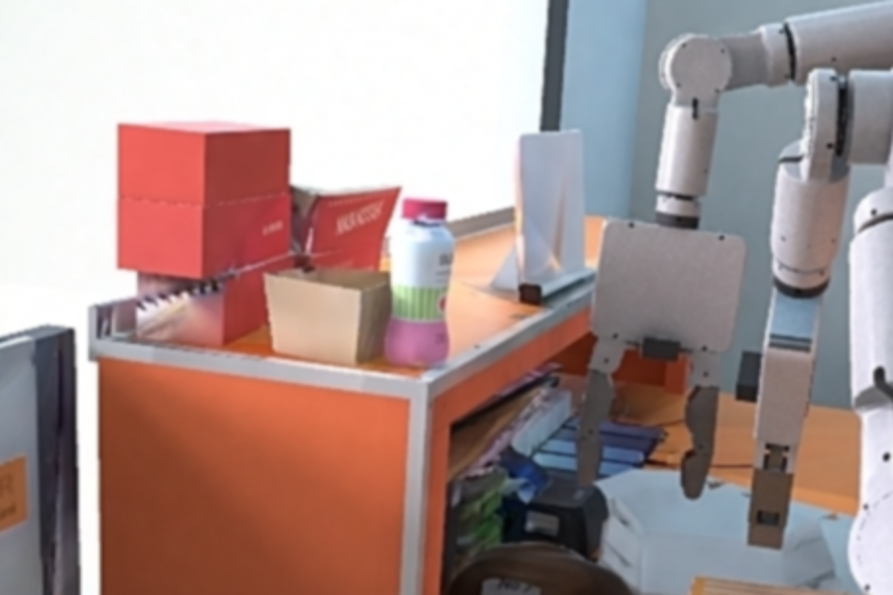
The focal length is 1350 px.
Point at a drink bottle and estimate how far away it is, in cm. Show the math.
Pixel: (430, 342)
Edge pixels: (415, 367), (424, 221)
Apparent size = √((424 - 415)² + (367 - 221)²) = 146 px
Real size ≈ 12.2 cm
Depth = focal length × real size / apparent size = 1350 × 12.2 / 146 = 112.8 cm
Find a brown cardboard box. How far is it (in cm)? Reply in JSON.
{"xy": [334, 328], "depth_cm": 113.7}
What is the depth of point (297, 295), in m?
1.138
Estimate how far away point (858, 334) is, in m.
0.882
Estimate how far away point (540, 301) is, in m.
1.508
